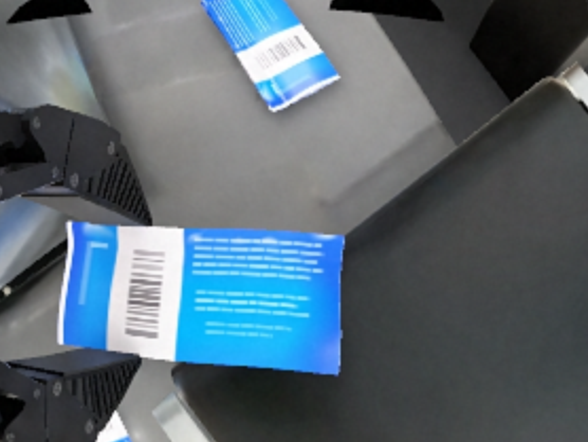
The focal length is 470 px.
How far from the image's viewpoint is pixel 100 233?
19.8 centimetres

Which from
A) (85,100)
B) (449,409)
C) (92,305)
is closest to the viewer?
(92,305)

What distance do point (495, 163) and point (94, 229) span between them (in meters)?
0.214

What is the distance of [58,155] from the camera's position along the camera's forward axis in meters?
0.125

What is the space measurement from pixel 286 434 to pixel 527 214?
0.594 ft

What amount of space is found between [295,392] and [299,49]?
0.245m

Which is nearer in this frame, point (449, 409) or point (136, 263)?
point (136, 263)

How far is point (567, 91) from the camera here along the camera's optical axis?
258 millimetres

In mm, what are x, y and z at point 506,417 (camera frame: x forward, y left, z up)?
(227, -118, -106)

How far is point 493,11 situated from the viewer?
0.642 m

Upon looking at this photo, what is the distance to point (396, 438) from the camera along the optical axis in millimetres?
230

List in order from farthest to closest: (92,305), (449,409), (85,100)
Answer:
1. (85,100)
2. (449,409)
3. (92,305)

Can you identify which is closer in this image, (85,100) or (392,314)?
(392,314)

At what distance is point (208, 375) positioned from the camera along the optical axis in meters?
0.243

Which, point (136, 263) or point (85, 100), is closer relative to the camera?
point (136, 263)

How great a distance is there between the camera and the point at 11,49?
0.214 metres

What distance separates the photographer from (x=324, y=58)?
0.344 meters

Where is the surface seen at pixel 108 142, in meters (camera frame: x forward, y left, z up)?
(0.157, 0.065, 0.028)

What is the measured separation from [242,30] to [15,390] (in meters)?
0.317

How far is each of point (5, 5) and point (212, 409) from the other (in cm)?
26.8

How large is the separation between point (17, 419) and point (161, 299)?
0.307ft

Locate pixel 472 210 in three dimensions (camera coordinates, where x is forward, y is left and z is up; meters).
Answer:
(0.249, -0.098, 0.007)

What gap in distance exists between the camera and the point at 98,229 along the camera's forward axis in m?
0.198
